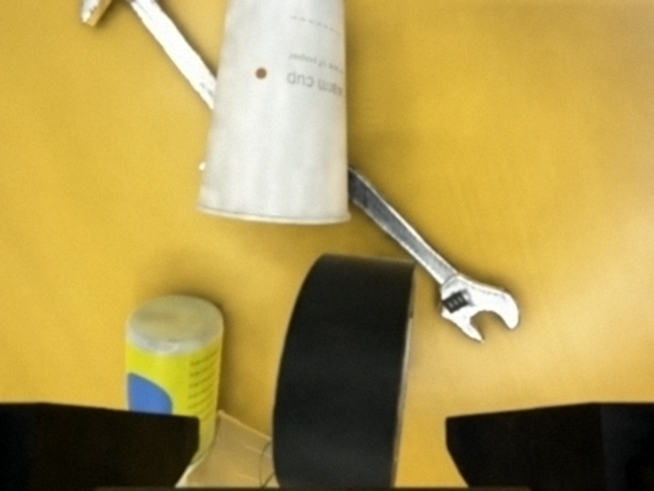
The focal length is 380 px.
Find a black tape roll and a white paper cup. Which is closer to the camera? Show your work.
Black tape roll: pixel (349, 380), depth ≈ 14.6 cm
White paper cup: pixel (288, 168), depth ≈ 17.4 cm
Compare the depths: 14.6 < 17.4
Closer: black tape roll
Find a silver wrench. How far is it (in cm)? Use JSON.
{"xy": [454, 284], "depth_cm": 23.1}
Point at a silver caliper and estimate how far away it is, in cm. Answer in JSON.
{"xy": [200, 78], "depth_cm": 24.3}
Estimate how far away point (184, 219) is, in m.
0.285
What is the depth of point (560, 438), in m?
0.077
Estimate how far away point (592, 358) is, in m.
0.232
